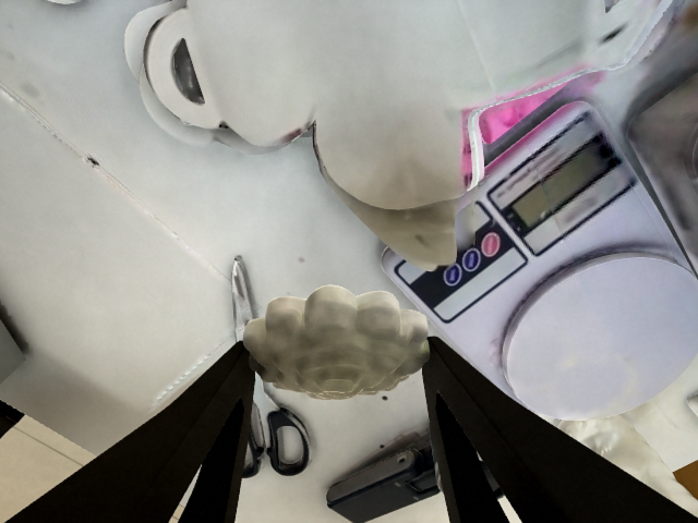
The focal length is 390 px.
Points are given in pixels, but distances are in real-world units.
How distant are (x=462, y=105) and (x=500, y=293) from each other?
0.126 meters

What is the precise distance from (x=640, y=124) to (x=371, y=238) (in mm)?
171

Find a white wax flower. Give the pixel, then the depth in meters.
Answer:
[349,362], 0.090 meters

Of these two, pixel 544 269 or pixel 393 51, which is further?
pixel 544 269

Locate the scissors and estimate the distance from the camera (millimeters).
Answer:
[265, 410], 307 millimeters

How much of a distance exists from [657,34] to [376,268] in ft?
0.684

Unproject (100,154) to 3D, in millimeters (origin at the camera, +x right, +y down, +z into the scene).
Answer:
(-146, -63, 226)

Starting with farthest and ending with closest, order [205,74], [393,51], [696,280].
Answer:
[696,280] > [393,51] > [205,74]

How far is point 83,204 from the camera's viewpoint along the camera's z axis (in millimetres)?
237

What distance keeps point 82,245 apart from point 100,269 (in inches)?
0.74

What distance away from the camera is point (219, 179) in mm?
236

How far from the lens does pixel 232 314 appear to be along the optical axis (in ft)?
0.906

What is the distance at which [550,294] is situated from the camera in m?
0.241

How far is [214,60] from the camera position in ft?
0.513

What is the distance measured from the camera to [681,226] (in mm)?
253

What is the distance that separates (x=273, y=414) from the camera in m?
0.308

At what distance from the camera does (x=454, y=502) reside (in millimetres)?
87

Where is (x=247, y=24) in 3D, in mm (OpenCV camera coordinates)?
(-42, -97, 157)

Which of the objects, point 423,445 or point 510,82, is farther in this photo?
point 423,445
